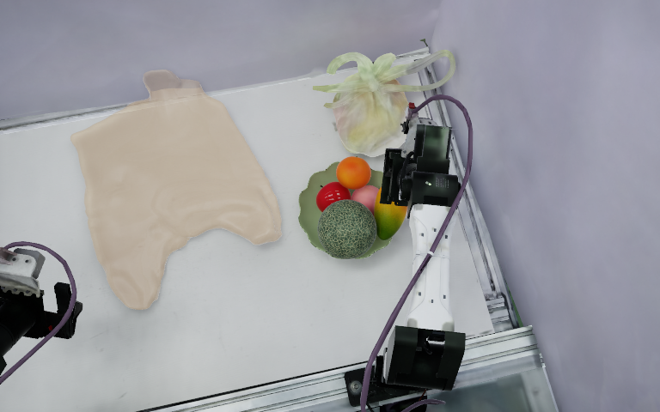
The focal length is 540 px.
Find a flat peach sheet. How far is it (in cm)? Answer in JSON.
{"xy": [145, 164], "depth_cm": 123.4}
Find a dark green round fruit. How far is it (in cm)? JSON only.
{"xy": [344, 225], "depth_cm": 108.6}
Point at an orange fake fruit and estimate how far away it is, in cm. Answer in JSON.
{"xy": [357, 170], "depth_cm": 115.0}
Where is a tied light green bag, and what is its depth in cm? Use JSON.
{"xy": [369, 92], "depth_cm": 121.9}
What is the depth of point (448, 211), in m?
0.775
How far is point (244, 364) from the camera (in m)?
1.144
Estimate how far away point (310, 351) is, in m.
1.151
